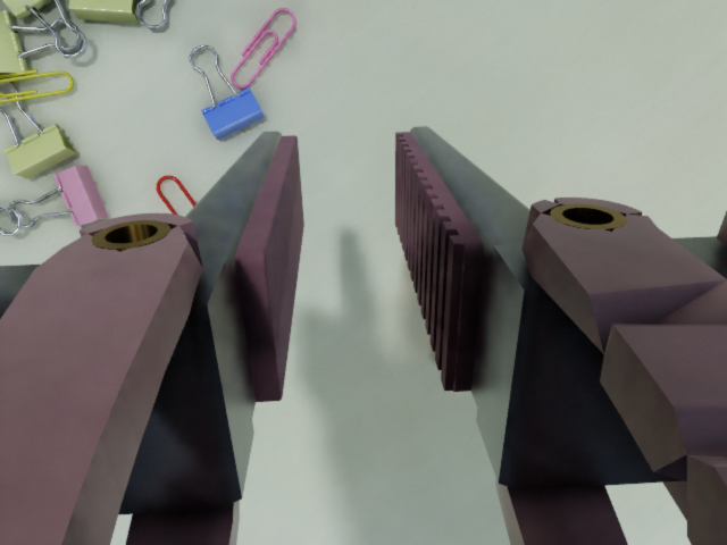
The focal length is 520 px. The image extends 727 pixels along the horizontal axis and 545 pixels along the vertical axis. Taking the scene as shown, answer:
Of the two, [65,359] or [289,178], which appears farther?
[289,178]

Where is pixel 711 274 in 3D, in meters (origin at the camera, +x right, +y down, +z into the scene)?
(0.023, 0.000, 0.034)

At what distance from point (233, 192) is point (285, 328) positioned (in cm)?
1.9

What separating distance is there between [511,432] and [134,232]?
3.8 cm

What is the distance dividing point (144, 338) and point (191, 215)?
3.4 centimetres

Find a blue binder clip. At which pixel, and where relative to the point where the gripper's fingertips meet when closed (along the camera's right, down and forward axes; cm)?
(245, 107), offset (-3.9, -4.1, 8.0)

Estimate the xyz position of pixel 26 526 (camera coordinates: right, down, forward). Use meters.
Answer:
(-0.012, 0.009, 0.018)

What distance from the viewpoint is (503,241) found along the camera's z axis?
0.171 feet

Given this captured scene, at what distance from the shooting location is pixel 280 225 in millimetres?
67

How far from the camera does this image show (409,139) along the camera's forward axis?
9.7 cm

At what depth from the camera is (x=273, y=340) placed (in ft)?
0.19

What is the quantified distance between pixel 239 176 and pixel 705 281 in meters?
0.06

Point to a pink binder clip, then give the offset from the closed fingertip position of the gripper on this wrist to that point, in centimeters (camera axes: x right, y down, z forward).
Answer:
[84, 194], offset (-9.3, -0.9, 7.5)

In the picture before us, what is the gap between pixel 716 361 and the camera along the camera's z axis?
2.6 centimetres

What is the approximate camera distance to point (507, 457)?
5.0cm

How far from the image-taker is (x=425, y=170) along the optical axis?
78 mm

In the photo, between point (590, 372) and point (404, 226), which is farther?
point (404, 226)

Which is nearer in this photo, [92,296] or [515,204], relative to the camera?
[92,296]

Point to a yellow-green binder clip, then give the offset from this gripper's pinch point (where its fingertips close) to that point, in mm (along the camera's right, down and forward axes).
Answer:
(34, 149), offset (-109, -24, 72)

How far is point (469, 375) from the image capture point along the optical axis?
0.199 ft
